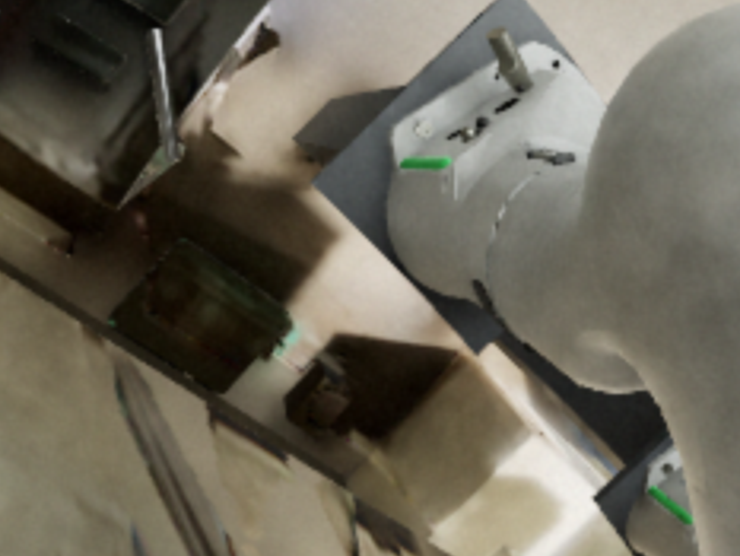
The distance from the camera to point [138, 144] is 17.9 inches.
As for point [455, 440] and the dark block near [74, 52], the farther away is point [455, 440].
Point [551, 500] lies at roughly 43.1 inches from the camera.
Behind point [681, 360], at a greater camera distance, sits point [595, 541], by 40.2 inches.
The range from the camera to point [398, 201] is 17.7 inches.
From the dark block near [74, 52] to point [595, 541] it is 50.6 inches.
Point [417, 446] appears at a camera distance of 50.6 inches.
distance from point [138, 144] to point [417, 446] is roughly 39.6 inches
